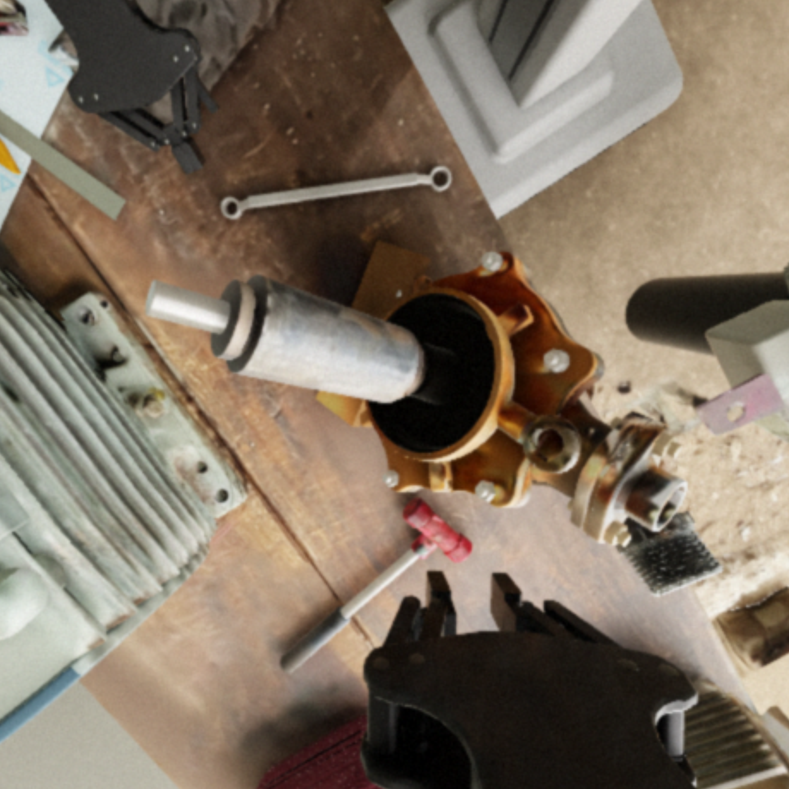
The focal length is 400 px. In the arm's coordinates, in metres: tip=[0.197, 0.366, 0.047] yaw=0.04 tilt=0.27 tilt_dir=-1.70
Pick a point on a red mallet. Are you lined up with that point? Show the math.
Red mallet: pixel (335, 621)
Going straight down, the gripper lands at: (439, 478)
Offset right in the image ≈ -0.095 m
Offset up in the image ≈ -0.265 m
Image right, in the arm's axes = (cos(yaw), sin(yaw)) = (cos(0.04), sin(0.04)) = (0.999, 0.040)
Image up, in the arm's axes = (-sin(yaw), cos(yaw)) = (-0.040, 0.999)
Move = offset right · image right + offset up · image up = -0.095 · (0.999, 0.040) + (-0.265) · (-0.040, 0.999) = (-0.084, -0.269) m
Goal = tip + move = (0.197, 0.366) + (-0.084, -0.269) = (0.113, 0.097) m
Distance to move = √((-0.084)² + (-0.269)²) = 0.282 m
Lined up (within 0.02 m)? 0.282 ≥ 0.02, so no
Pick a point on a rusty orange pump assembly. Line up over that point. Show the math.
Rusty orange pump assembly: pixel (496, 402)
Going straight down, the gripper lands at: (439, 478)
Offset right in the image ≈ 0.028 m
Offset up in the image ≈ 0.066 m
Image right, in the arm's axes = (cos(yaw), sin(yaw)) = (cos(0.04), sin(0.04)) = (0.999, 0.040)
Image up, in the arm's axes = (-sin(yaw), cos(yaw)) = (-0.040, 0.999)
Move = offset right · image right + offset up · image up = 0.028 · (0.999, 0.040) + 0.066 · (-0.040, 0.999) = (0.025, 0.067) m
Goal = tip + move = (0.197, 0.366) + (0.025, 0.067) = (0.222, 0.433) m
Distance to move = √(0.025² + 0.067²) = 0.072 m
Already lined up (within 0.02 m)? 0.072 ≥ 0.02, so no
